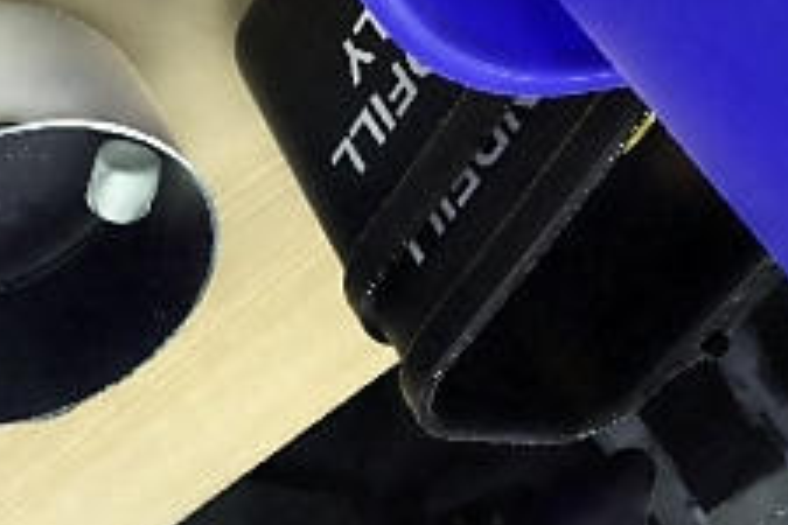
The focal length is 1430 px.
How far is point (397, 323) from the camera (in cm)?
51.0
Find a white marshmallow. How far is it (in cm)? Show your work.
Position in the image: (120, 201)
Edge pixels: (112, 220), (134, 144)
Span in the image = √((134 − 112)² + (220 − 144)²) = 79 px
Real span ≈ 3.4 cm
Distance = focal length × real span / span in the image = 1430 × 3.4 / 79 = 61.5 cm
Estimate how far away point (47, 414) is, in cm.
62.5
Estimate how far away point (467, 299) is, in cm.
47.5
